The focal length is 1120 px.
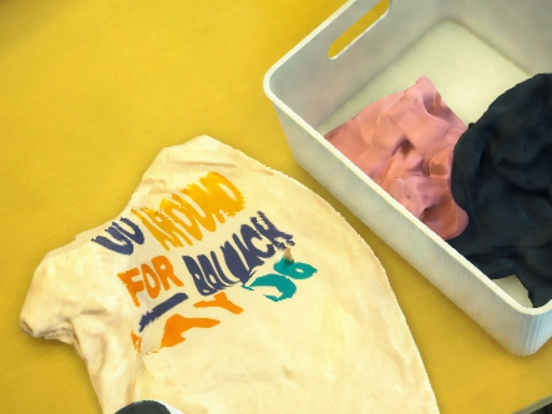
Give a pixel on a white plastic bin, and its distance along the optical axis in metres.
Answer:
(425,28), 1.336 metres

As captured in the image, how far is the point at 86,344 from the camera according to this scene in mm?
1209

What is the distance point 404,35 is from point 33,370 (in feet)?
1.86

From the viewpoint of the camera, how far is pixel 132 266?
48.57 inches

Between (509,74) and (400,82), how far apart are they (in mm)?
127

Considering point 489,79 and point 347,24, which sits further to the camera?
point 489,79

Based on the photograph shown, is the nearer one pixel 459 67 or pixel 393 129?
pixel 393 129

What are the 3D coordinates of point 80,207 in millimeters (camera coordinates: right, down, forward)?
(-227, 1, 1313)

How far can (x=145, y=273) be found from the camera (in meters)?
1.25

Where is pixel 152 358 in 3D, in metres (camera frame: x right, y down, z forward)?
(-0.131, 0.160, 1.199)

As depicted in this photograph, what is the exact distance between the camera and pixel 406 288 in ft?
3.98

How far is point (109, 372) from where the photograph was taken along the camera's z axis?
1.20 m

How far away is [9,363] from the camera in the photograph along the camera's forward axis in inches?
48.76

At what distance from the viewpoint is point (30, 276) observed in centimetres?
128.3

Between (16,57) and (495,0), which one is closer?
(495,0)

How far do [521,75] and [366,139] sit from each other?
0.684 ft

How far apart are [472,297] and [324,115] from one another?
30.7 centimetres

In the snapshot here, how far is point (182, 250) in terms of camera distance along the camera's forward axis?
1.26m
